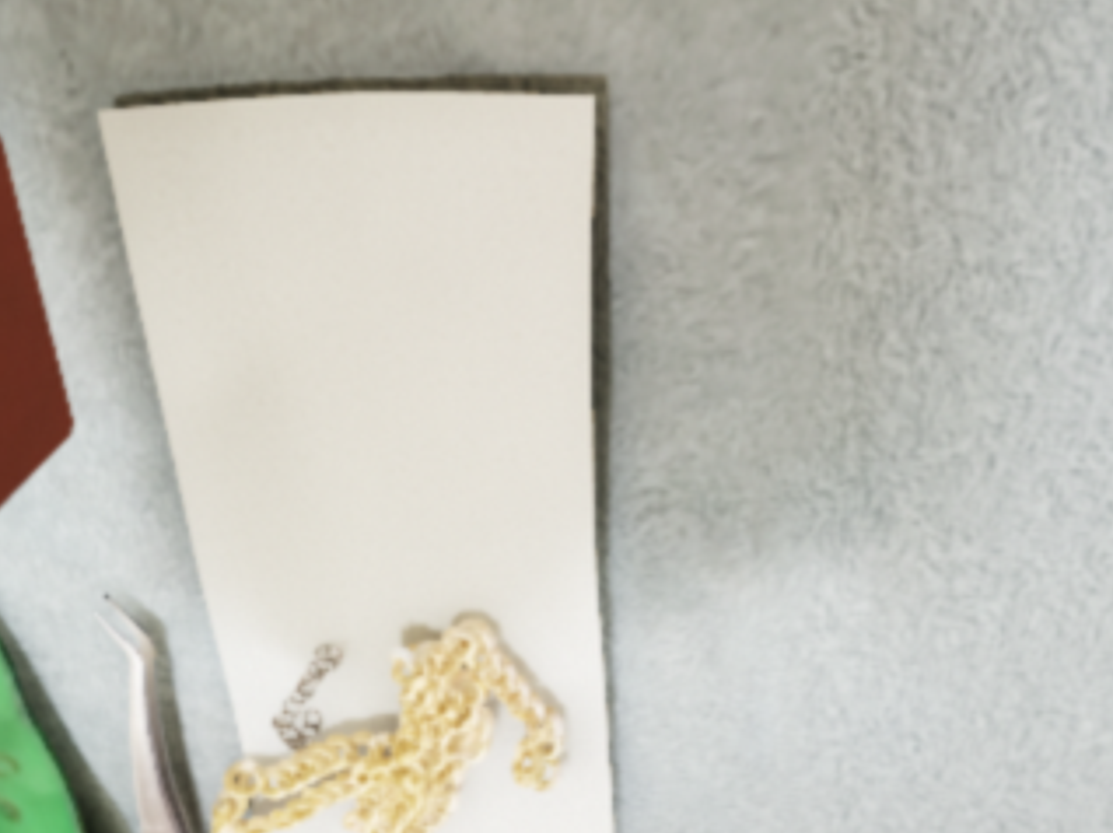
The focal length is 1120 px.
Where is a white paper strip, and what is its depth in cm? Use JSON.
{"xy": [400, 295], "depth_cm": 17.9}
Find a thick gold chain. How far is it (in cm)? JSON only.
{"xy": [449, 708], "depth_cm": 20.8}
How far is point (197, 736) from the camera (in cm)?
22.6
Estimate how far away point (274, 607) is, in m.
0.206
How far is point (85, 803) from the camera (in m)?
0.233
